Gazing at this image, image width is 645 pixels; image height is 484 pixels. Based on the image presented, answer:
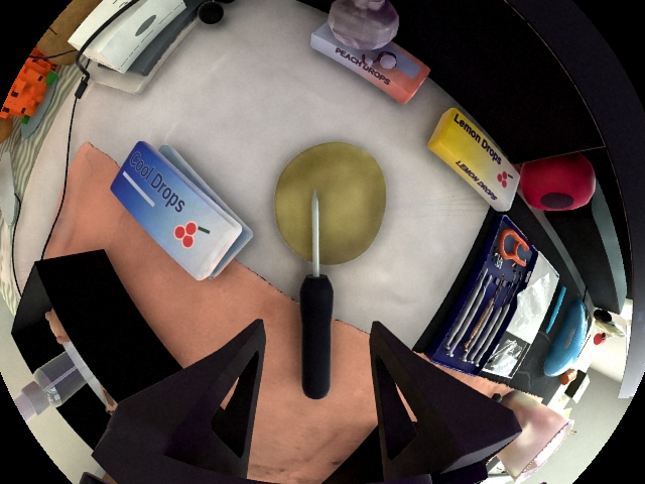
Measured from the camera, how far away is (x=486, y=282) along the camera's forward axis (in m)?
0.164

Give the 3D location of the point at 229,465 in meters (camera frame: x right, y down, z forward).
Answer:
(-0.031, 0.073, 0.050)

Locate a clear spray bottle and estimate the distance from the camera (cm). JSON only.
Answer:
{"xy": [87, 374], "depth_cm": 9.6}

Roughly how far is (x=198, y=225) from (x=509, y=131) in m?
0.229

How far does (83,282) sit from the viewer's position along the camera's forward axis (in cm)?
9.9

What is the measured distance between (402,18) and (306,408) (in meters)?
0.301

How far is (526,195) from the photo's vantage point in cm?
15.9

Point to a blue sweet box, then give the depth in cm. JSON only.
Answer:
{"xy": [147, 177], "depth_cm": 10.6}

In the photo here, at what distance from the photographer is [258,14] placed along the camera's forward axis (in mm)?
132

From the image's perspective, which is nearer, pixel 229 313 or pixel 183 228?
pixel 183 228

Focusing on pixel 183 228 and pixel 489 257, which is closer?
pixel 183 228

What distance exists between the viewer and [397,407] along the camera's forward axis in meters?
0.078

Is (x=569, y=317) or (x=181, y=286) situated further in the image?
(x=569, y=317)

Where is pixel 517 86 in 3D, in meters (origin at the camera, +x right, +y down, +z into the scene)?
(0.128, -0.102, 0.096)

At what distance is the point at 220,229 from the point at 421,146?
14.6cm

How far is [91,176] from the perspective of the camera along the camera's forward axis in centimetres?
12.7

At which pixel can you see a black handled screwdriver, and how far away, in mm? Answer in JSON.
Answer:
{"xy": [317, 335], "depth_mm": 135}

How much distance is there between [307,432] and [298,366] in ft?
0.251

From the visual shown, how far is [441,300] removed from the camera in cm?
16.7

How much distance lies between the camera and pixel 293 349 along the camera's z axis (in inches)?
6.11
